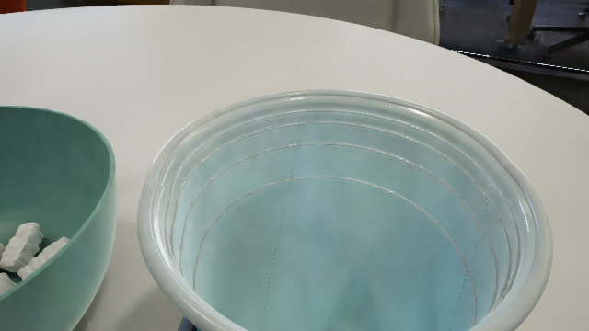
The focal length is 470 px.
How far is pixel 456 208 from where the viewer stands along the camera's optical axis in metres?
0.130

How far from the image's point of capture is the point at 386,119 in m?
0.146

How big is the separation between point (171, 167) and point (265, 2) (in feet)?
3.161

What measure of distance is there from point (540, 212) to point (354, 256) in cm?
8.4

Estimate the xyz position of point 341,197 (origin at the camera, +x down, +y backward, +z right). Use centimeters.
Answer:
(1.1, -16.3, 1.7)

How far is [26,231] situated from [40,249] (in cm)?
1.3

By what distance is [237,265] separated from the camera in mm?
158

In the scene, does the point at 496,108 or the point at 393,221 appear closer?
the point at 393,221

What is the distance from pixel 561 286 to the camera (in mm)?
234

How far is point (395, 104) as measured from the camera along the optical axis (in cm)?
14.4

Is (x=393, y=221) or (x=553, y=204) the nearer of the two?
(x=393, y=221)

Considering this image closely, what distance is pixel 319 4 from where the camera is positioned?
1000 millimetres

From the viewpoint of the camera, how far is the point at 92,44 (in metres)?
0.536

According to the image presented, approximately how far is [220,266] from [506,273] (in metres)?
0.085

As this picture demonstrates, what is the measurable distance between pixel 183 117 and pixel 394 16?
73.0 centimetres

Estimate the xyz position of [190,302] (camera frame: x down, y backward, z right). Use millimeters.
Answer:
(23, -78, -17)

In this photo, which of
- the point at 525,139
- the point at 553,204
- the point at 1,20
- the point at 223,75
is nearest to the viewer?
the point at 553,204

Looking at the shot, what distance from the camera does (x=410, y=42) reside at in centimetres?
54.2

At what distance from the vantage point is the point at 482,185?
0.390 feet

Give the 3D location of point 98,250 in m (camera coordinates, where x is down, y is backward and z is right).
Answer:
(0.033, -0.182, -0.077)

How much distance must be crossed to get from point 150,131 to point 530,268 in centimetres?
32.6

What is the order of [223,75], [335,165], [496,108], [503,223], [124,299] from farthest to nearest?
[223,75] > [496,108] > [124,299] > [335,165] > [503,223]

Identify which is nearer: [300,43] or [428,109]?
[428,109]
